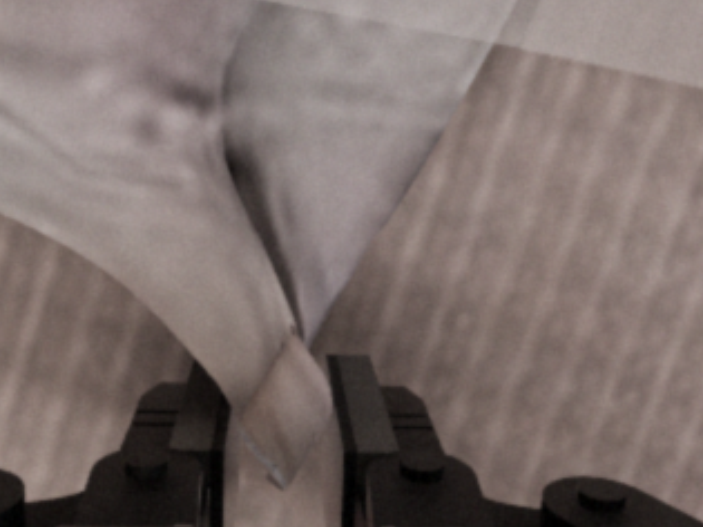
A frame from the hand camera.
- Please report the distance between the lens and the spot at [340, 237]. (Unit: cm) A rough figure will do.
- Around 16 cm.
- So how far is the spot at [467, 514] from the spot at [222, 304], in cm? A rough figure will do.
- I'd say 4 cm.
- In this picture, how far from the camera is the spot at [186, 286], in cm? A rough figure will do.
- 13 cm or so.
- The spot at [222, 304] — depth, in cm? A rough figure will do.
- About 13 cm.
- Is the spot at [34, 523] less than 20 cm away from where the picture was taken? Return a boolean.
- True
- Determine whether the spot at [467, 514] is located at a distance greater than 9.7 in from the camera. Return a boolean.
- False
